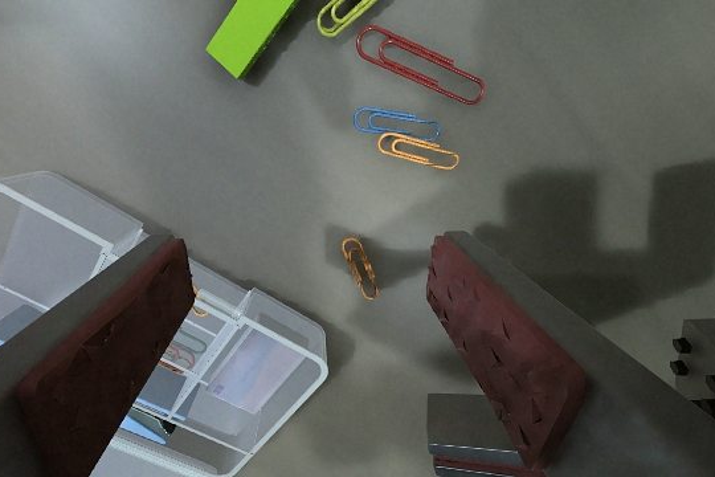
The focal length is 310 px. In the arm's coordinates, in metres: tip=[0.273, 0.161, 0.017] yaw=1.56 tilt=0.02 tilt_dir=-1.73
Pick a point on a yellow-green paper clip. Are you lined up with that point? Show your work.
Yellow-green paper clip: at (362, 7)
Going straight down, the gripper lands at: (314, 199)
Error right in the picture: about 0.016 m
Error up in the picture: about 0.064 m
Picture right, in the arm's axes = (cos(yaw), sin(yaw)) = (cos(1.56), sin(1.56)) = (0.011, 1.000)
Picture up, in the arm's axes = (-sin(yaw), cos(yaw)) = (-1.000, 0.011)
Move = error right * picture right + error up * picture up = 0.016 * (0.011, 1.000) + 0.064 * (-1.000, 0.011) = (-0.064, 0.017) m
Goal = tip + move = (0.273, 0.161) + (-0.064, 0.017) = (0.209, 0.178) m
Length of the move = sqrt((-0.064)^2 + 0.017^2) = 0.066 m
Lined up (within 0.02 m)? 0.066 >= 0.02, so no
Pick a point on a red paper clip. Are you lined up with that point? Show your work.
Red paper clip: at (423, 77)
Going straight down, the gripper lands at: (314, 199)
Error right in the picture: about 0.039 m
Error up in the picture: about 0.044 m
Picture right, in the arm's axes = (cos(yaw), sin(yaw)) = (cos(1.56), sin(1.56)) = (0.011, 1.000)
Picture up, in the arm's axes = (-sin(yaw), cos(yaw)) = (-1.000, 0.011)
Move = error right * picture right + error up * picture up = 0.039 * (0.011, 1.000) + 0.044 * (-1.000, 0.011) = (-0.044, 0.039) m
Goal = tip + move = (0.273, 0.161) + (-0.044, 0.039) = (0.229, 0.200) m
Length of the move = sqrt((-0.044)^2 + 0.039^2) = 0.059 m
Lined up (within 0.02 m)? 0.059 >= 0.02, so no
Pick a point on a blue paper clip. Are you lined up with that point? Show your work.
Blue paper clip: at (380, 110)
Going straight down, the gripper lands at: (314, 199)
Error right in the picture: about 0.025 m
Error up in the picture: about 0.033 m
Picture right, in the arm's axes = (cos(yaw), sin(yaw)) = (cos(1.56), sin(1.56)) = (0.011, 1.000)
Picture up, in the arm's axes = (-sin(yaw), cos(yaw)) = (-1.000, 0.011)
Move = error right * picture right + error up * picture up = 0.025 * (0.011, 1.000) + 0.033 * (-1.000, 0.011) = (-0.033, 0.025) m
Goal = tip + move = (0.273, 0.161) + (-0.033, 0.025) = (0.240, 0.186) m
Length of the move = sqrt((-0.033)^2 + 0.025^2) = 0.041 m
Lined up (within 0.02 m)? 0.041 >= 0.02, so no
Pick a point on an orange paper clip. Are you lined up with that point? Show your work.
Orange paper clip: at (429, 145)
Going straight down, the gripper lands at: (314, 199)
Error right in the picture: about 0.043 m
Error up in the picture: about 0.021 m
Picture right, in the arm's axes = (cos(yaw), sin(yaw)) = (cos(1.56), sin(1.56)) = (0.011, 1.000)
Picture up, in the arm's axes = (-sin(yaw), cos(yaw)) = (-1.000, 0.011)
Move = error right * picture right + error up * picture up = 0.043 * (0.011, 1.000) + 0.021 * (-1.000, 0.011) = (-0.021, 0.043) m
Goal = tip + move = (0.273, 0.161) + (-0.021, 0.043) = (0.252, 0.204) m
Length of the move = sqrt((-0.021)^2 + 0.043^2) = 0.048 m
Lined up (within 0.02 m)? 0.048 >= 0.02, so no
